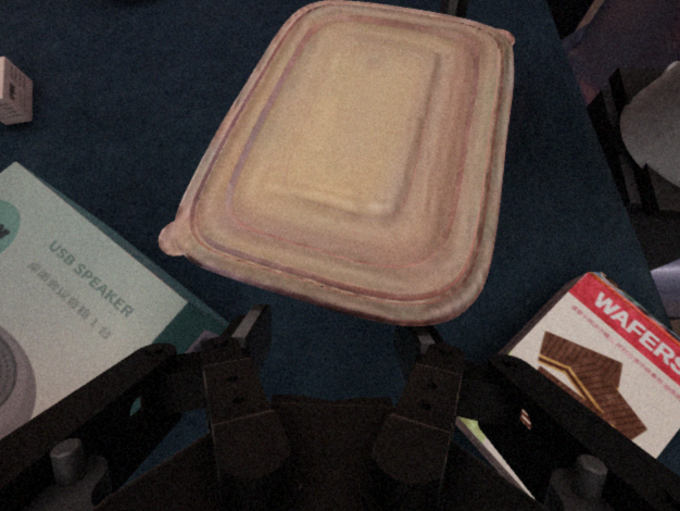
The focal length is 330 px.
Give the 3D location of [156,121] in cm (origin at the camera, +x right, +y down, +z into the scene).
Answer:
(-19.2, -14.0, 35.7)

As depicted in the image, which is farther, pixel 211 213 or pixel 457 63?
pixel 457 63

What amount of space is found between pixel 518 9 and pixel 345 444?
527 millimetres

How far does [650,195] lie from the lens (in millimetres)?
306

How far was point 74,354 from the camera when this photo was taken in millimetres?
169

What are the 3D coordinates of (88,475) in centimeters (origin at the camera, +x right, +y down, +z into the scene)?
(-5.2, 4.5, 6.6)

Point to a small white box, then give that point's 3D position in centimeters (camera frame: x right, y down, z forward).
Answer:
(10, 92), at (-33.1, -16.2, 34.1)

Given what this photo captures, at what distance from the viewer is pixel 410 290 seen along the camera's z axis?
0.395ft

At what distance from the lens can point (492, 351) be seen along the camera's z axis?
260 millimetres

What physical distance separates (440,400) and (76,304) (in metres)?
0.197

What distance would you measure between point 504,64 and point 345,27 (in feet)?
0.291

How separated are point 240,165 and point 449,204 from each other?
0.091 m

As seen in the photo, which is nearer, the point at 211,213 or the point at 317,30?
the point at 211,213

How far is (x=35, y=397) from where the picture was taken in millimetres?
161

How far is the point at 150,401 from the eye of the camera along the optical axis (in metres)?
0.099

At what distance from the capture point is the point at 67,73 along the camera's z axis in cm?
38.7

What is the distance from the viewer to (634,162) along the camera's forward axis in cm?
32.7

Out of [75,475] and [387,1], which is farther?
[387,1]
